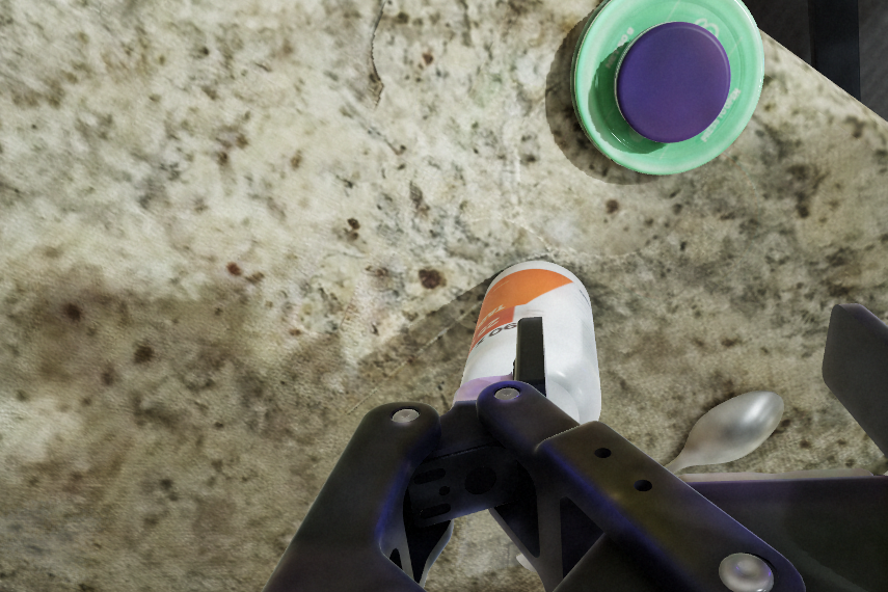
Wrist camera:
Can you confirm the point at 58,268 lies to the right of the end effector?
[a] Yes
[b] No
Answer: [b]
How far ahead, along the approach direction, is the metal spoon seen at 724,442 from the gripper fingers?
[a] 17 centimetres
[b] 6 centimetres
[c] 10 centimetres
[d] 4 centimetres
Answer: [c]
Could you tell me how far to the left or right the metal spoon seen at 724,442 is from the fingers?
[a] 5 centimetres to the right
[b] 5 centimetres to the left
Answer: [a]
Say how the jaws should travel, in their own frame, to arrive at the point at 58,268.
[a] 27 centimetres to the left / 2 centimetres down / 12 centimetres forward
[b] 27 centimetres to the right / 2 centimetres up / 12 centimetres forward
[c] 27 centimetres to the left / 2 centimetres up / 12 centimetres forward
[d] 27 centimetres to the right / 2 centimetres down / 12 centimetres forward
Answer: [a]
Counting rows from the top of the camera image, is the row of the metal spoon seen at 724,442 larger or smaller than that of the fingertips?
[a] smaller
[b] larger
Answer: [b]
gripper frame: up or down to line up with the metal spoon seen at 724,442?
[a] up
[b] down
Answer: [b]
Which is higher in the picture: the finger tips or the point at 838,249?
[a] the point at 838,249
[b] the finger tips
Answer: [a]
